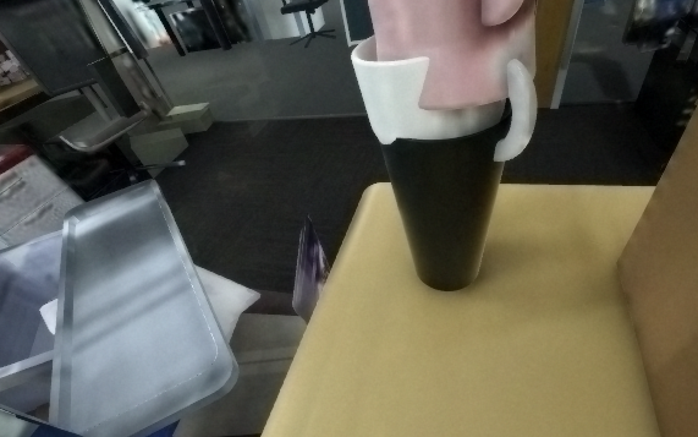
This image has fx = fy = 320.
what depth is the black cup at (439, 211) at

17.4 centimetres.

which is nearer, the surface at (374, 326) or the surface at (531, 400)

The surface at (531, 400).

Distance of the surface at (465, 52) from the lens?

12.0 centimetres.

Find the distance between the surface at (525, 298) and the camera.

21.6 centimetres.

